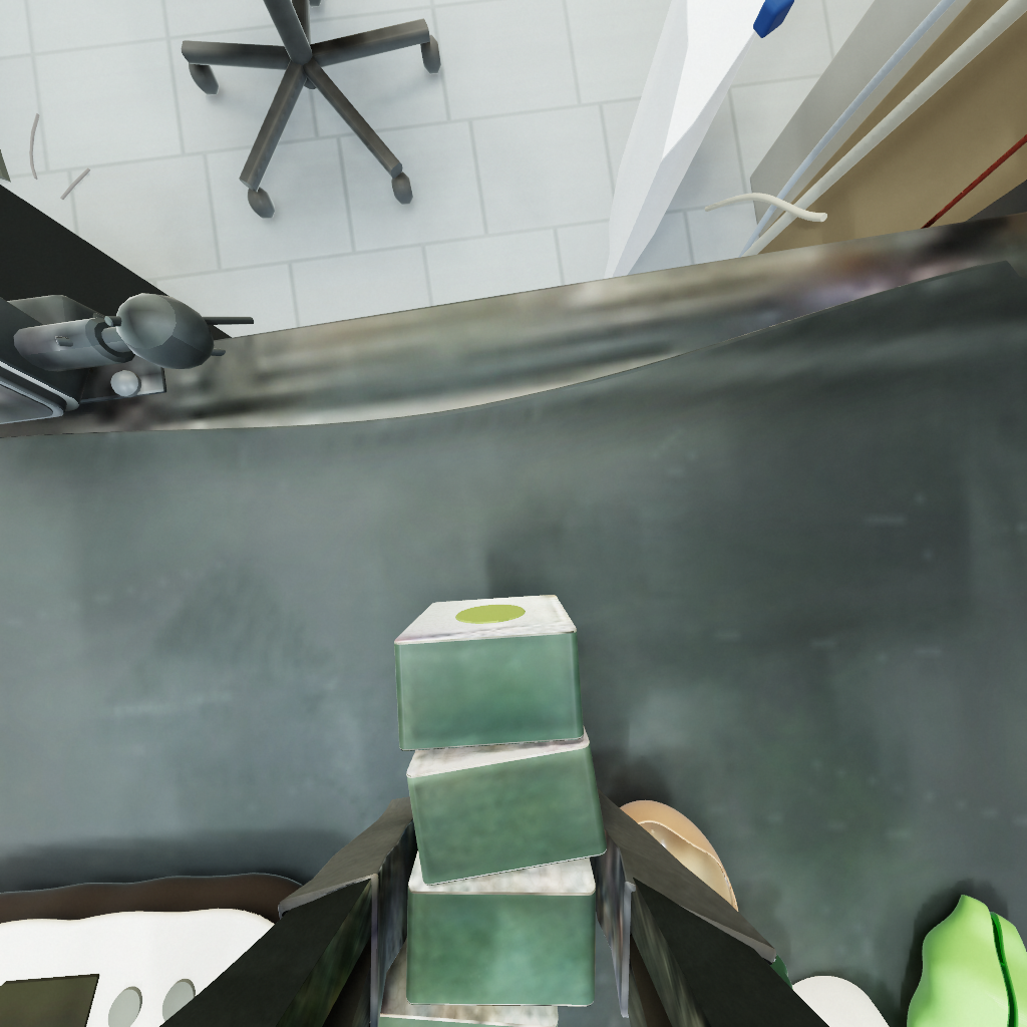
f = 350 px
- Does a 15 mm opening suffice to grasp the green box at (495,663) across its width? Write 1 for yes and 0 for no.
= 0
- Estimate, in the real 3D scene, the distance from the office chair at (296,26) to the green box at (495,663). I need it in mm. Number only.
= 1327
- I'd like the distance from the camera to the green box at (495,663). I need it in mm. Number only.
= 69
